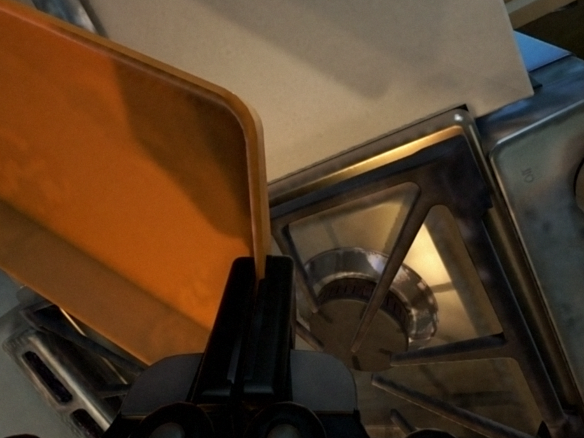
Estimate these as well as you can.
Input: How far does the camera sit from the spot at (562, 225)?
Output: About 199 mm.
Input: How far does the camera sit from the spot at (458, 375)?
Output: About 367 mm.
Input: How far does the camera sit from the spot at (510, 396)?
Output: About 355 mm.
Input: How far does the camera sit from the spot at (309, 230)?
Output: About 338 mm.
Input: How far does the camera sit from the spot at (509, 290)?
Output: About 220 mm.
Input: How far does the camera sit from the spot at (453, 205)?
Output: About 202 mm.
